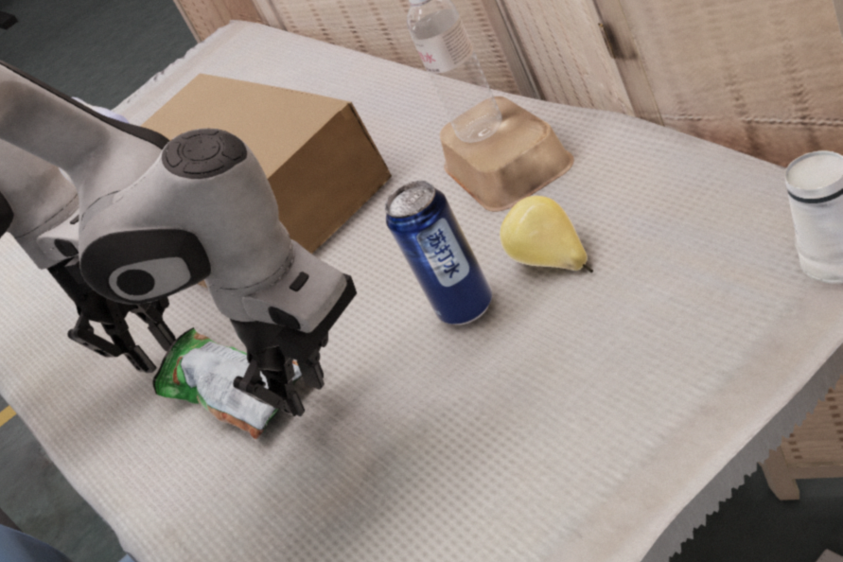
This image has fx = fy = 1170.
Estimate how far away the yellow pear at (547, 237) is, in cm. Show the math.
Real span ≈ 7.1 cm
Opposite edges: (544, 266), (552, 199)
Apparent span = √((552 - 544)² + (266 - 199)²) = 67 px
Distance from the camera = focal length · real span / apparent span = 1170 · 7.1 / 67 = 124.0 cm
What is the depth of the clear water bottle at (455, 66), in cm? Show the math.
Real span ≈ 5.8 cm
Opposite edges: (430, 78), (476, 57)
Apparent span = √((476 - 430)² + (78 - 57)²) = 51 px
Distance from the camera = focal length · real span / apparent span = 1170 · 5.8 / 51 = 133.1 cm
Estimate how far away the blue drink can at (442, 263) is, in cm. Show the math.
Real span ≈ 16.0 cm
Opposite edges: (403, 185), (471, 321)
Apparent span = √((471 - 403)² + (321 - 185)²) = 152 px
Distance from the camera = focal length · real span / apparent span = 1170 · 16.0 / 152 = 123.2 cm
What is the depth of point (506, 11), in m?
1.777
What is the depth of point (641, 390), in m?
1.052
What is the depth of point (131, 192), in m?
1.000
